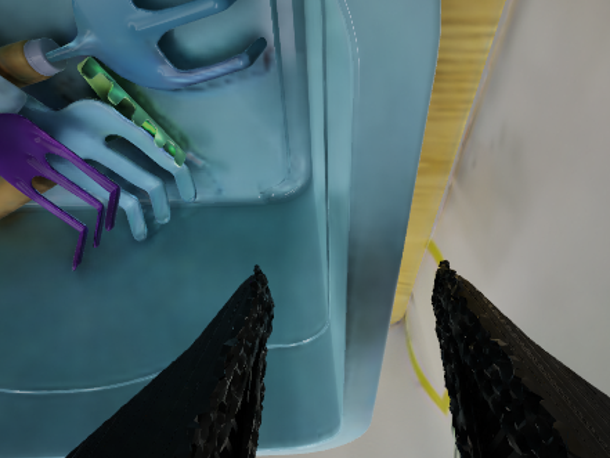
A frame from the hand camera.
Operator: Tell me the distance from the viewpoint to the purple rake near (x=15, y=140).
Robot: 0.225 meters.
Operator: Please determine how far apart the spot at pixel (x=354, y=259) and the purple rake near (x=15, y=140) are.
Robot: 0.225 meters.
Operator: Need depth of the spot at pixel (x=378, y=108) from the camera.
Robot: 0.063 meters.
Operator: How far does the spot at pixel (x=170, y=26) lie from the point of view of this shot?
Robot: 0.193 meters.
Operator: What is the depth value of the spot at pixel (x=183, y=10)?
Robot: 0.187 meters.
Operator: Find the depth of the spot at pixel (x=237, y=245).
Robot: 0.274 meters.
